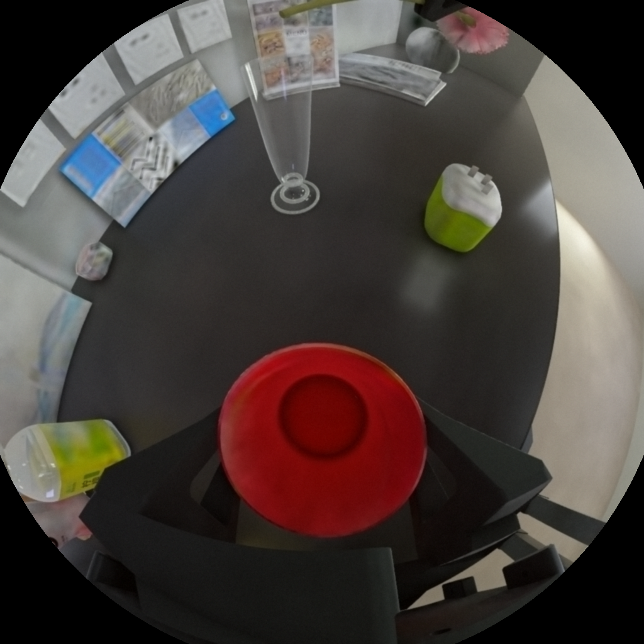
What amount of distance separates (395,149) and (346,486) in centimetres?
35.9

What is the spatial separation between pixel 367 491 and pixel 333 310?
0.474 ft

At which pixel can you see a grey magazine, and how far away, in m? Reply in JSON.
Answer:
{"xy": [399, 79], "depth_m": 0.304}

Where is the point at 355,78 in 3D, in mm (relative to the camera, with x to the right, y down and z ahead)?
(67, -492, 302)

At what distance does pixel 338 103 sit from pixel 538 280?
0.41 meters

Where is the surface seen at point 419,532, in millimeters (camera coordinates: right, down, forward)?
(39, 85, 64)

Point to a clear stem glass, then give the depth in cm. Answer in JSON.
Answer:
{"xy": [282, 99], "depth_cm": 10.5}

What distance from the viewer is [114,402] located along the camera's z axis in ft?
0.60

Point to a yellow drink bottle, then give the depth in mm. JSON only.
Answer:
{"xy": [90, 456], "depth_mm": 114}

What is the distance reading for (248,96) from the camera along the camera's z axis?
0.30 meters

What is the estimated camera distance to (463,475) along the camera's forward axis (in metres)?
0.05

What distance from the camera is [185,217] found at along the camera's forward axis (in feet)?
0.76

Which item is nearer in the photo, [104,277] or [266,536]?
[266,536]

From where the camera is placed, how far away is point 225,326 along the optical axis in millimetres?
200

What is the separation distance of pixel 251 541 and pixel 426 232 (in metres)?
0.36

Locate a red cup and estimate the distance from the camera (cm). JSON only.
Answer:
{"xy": [324, 470], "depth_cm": 12.3}

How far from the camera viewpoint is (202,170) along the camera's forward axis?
0.817 ft

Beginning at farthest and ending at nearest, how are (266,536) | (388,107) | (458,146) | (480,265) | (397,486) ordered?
(388,107) > (458,146) > (480,265) > (266,536) > (397,486)

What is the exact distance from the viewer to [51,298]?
143mm

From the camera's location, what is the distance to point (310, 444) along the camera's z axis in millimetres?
149

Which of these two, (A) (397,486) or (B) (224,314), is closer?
(A) (397,486)

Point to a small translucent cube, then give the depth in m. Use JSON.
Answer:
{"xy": [96, 253], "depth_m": 0.190}
